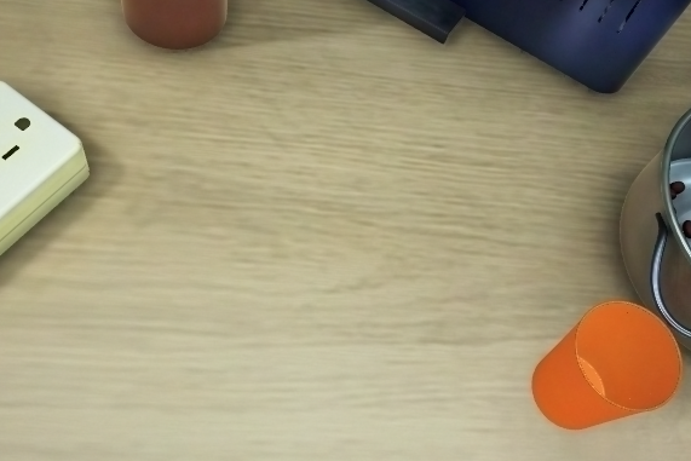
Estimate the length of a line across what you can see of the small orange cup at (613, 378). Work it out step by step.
True size ≈ 3.9 cm
Edge pixels: (567, 332), (646, 411)
Size in the image = √((646 - 567)² + (411 - 332)²) = 112 px
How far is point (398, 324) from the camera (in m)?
0.312
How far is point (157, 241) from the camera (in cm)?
31.1
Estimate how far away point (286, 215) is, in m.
0.326
